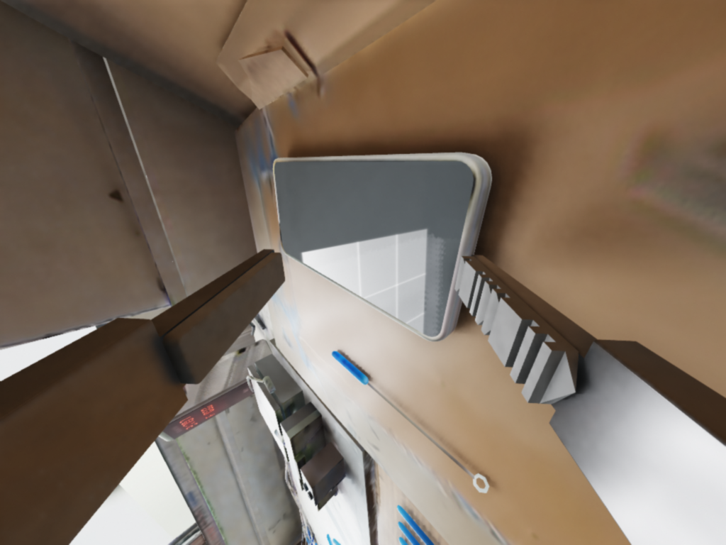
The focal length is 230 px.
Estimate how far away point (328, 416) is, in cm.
25.7
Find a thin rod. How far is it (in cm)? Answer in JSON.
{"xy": [360, 375], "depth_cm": 17.4}
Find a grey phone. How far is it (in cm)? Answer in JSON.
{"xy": [371, 231], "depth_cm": 11.6}
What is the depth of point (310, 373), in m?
0.267
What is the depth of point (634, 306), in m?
0.063
